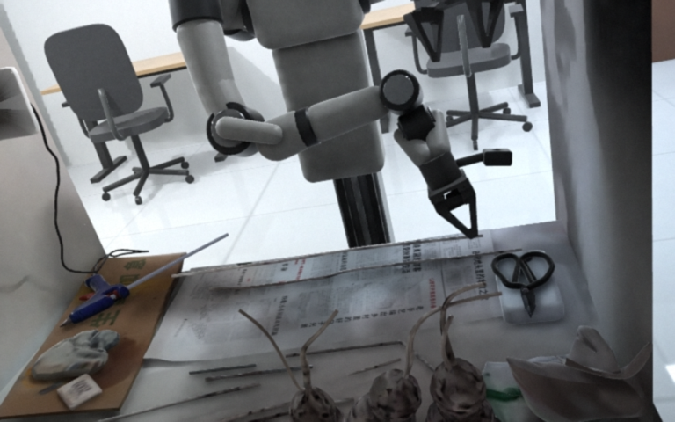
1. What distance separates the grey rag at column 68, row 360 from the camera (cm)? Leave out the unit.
88.9
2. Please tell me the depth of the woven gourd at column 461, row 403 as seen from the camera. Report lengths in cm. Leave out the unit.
56.9
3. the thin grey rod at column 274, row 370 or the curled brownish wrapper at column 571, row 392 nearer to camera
curled brownish wrapper
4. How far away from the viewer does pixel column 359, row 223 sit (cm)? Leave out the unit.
140.2
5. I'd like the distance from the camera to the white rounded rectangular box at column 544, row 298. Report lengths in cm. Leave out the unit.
80.2
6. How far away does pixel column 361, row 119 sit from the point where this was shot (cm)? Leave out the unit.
95.6
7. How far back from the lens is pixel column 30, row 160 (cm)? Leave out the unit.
106.4
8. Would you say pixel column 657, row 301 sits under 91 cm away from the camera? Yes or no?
No.
